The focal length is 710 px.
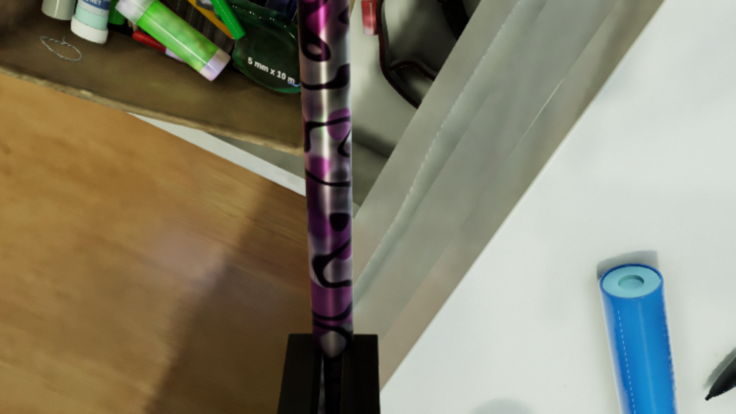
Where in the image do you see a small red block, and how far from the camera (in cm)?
(367, 22), 58.0 cm

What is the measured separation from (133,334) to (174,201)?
268mm

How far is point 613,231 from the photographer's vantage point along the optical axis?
23.5 centimetres

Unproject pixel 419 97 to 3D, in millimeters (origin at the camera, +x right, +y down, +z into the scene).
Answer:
(45, -96, 624)

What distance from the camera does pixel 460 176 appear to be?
356mm

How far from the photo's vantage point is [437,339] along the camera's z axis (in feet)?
0.845

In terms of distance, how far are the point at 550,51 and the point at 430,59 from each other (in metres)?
0.300

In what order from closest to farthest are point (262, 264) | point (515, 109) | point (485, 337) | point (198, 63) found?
point (485, 337), point (515, 109), point (198, 63), point (262, 264)

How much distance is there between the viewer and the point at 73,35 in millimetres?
468

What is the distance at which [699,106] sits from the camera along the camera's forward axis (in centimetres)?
21.5

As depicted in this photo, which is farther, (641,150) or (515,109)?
(515,109)

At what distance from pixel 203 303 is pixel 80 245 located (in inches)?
8.24

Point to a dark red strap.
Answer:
(384, 39)

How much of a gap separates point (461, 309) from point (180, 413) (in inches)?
44.13

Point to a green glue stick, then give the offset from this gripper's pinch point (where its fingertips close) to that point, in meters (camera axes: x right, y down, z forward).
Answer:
(138, 11), offset (-0.131, -0.151, 0.284)

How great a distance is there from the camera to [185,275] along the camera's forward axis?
1.125 m

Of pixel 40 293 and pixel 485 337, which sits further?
pixel 40 293

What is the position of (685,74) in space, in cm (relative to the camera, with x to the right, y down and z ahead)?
(9.4, -3.9, 21.1)

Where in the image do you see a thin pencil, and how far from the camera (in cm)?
(333,334), 13.1 cm

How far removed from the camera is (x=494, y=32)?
38.9cm

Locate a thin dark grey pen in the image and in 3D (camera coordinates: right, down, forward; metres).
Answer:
(719, 385), at (0.126, 0.064, 0.256)

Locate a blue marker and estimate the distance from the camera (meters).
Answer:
(646, 384), 0.239 meters

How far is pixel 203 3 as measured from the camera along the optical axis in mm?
433
